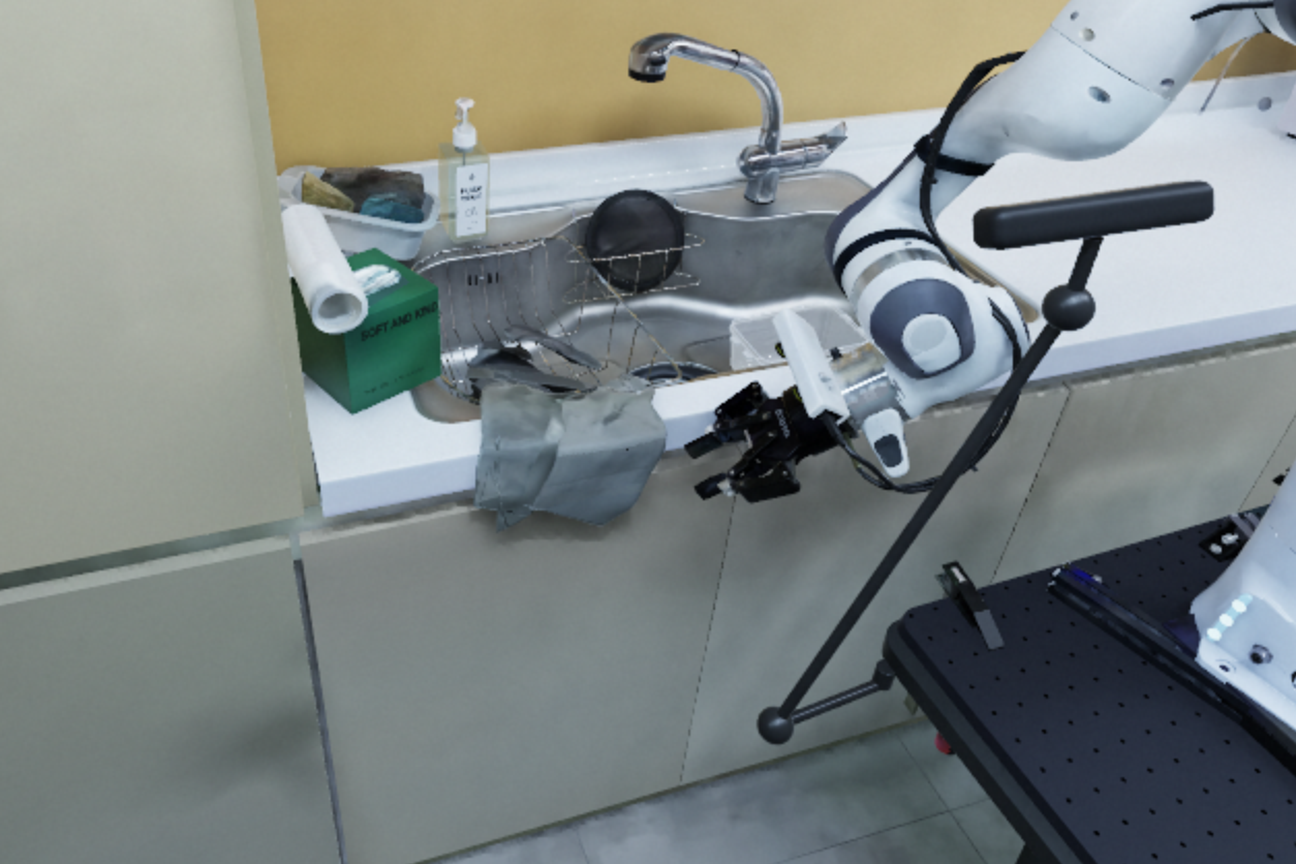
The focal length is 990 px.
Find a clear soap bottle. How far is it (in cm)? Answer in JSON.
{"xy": [466, 211], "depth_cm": 143.3}
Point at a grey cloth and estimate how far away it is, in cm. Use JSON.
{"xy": [592, 482], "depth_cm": 108.3}
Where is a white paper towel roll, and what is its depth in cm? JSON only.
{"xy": [309, 232], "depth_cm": 108.4}
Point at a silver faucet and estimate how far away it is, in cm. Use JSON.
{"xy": [761, 156], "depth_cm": 154.0}
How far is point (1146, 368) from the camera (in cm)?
135.3
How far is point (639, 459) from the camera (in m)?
1.079
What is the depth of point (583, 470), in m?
1.063
